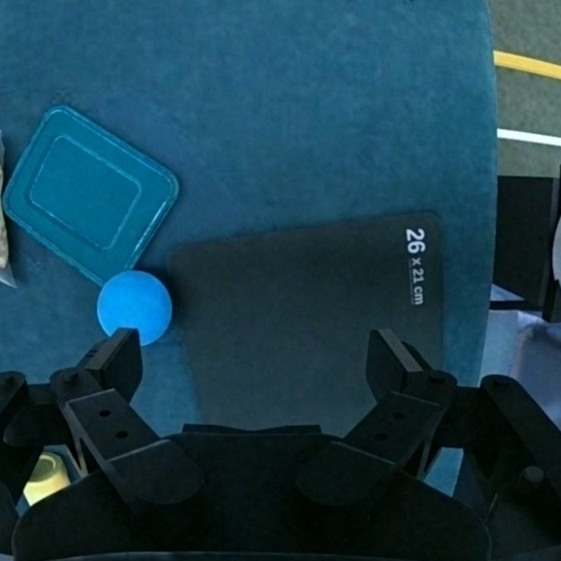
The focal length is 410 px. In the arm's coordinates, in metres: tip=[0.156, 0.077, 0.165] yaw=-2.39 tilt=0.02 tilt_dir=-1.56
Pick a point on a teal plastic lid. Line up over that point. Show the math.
Teal plastic lid: at (83, 199)
Where the gripper would land: (252, 252)
Offset right in the image ≈ -0.152 m
Offset up in the image ≈ 0.048 m
Image right, in the arm's axes = (cos(yaw), sin(yaw)) = (cos(-2.39), sin(-2.39)) = (-0.731, -0.683)
Image up, in the arm's axes = (-sin(yaw), cos(yaw)) = (0.683, -0.731)
Move = offset right * image right + offset up * image up = -0.152 * (-0.731, -0.683) + 0.048 * (0.683, -0.731) = (0.144, 0.069) m
Goal = tip + move = (0.156, 0.077) + (0.144, 0.069) = (0.300, 0.146) m
Length of the move = sqrt(0.144^2 + 0.069^2) = 0.160 m
Already lined up (within 0.02 m)? 0.160 >= 0.02, so no
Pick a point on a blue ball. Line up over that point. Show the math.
Blue ball: at (149, 297)
Where the gripper would land: (252, 252)
Offset right in the image ≈ -0.079 m
Offset up in the image ≈ -0.026 m
Image right, in the arm's axes = (cos(yaw), sin(yaw)) = (cos(-2.39), sin(-2.39)) = (-0.731, -0.683)
Image up, in the arm's axes = (-sin(yaw), cos(yaw)) = (0.683, -0.731)
Move = offset right * image right + offset up * image up = -0.079 * (-0.731, -0.683) + (-0.026) * (0.683, -0.731) = (0.040, 0.073) m
Goal = tip + move = (0.156, 0.077) + (0.040, 0.073) = (0.196, 0.150) m
Length of the move = sqrt(0.040^2 + 0.073^2) = 0.083 m
Already lined up (within 0.02 m)? 0.083 >= 0.02, so no
